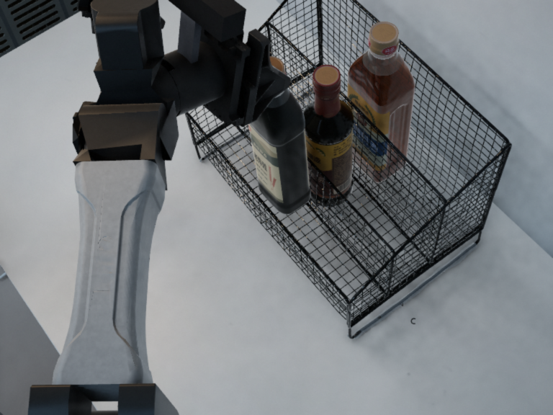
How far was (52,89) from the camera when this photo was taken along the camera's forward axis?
136.4 centimetres

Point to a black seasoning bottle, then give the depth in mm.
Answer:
(285, 121), 947 mm

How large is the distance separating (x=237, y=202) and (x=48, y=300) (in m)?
0.291

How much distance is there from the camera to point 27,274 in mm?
1203

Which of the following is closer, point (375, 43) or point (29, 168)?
point (375, 43)

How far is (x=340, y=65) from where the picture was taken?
4.441 ft

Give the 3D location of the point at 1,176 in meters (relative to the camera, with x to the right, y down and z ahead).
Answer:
(-0.404, -0.045, 1.287)

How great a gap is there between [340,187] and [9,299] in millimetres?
1149

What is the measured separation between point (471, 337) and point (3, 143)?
73.7 cm

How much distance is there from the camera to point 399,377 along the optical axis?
109.7 centimetres

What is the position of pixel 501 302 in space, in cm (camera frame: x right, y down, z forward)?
(29.2, 12.4, 113.9)

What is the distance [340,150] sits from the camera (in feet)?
3.502

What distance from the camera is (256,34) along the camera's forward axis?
807mm

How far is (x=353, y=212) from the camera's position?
122.0cm

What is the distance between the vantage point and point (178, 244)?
121.2 centimetres

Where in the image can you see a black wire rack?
(376, 319)

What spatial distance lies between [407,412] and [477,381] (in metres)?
0.097

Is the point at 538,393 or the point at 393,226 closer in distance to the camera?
the point at 538,393

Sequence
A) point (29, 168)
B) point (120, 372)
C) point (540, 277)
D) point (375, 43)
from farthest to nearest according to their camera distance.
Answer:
point (29, 168), point (540, 277), point (375, 43), point (120, 372)
